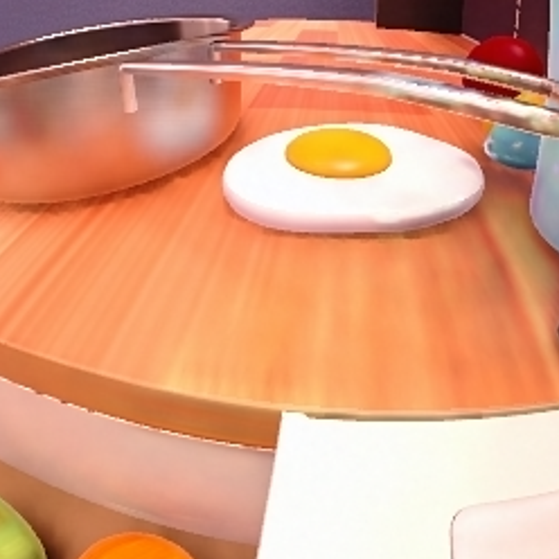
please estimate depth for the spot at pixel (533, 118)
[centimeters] About 2.7 centimeters
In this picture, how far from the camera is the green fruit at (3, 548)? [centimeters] About 6.5 centimeters
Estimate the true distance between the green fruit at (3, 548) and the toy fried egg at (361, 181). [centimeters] About 11.3 centimeters
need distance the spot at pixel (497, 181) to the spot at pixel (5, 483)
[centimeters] About 16.9 centimeters
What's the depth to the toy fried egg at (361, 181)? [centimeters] About 6.9 centimeters
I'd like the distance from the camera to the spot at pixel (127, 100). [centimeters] About 6.1 centimeters
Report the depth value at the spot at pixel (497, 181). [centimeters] About 7.9 centimeters
